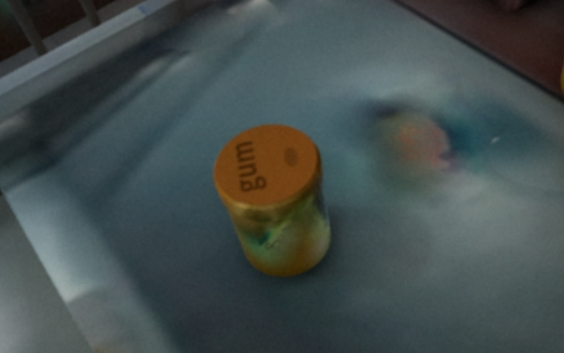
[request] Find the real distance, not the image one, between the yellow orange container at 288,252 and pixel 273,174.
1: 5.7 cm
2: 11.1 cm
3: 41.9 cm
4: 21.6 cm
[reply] 1: 5.7 cm
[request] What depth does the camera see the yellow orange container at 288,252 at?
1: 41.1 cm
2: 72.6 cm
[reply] 1: 41.1 cm
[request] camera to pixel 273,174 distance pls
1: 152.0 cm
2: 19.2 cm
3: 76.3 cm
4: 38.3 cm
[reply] 4: 38.3 cm
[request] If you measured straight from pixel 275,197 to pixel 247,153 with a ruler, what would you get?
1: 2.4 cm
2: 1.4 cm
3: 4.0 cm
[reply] 3: 4.0 cm
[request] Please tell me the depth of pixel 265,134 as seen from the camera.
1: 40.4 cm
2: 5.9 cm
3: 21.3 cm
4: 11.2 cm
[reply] 1: 40.4 cm
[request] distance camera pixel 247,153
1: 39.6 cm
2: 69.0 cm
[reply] 1: 39.6 cm
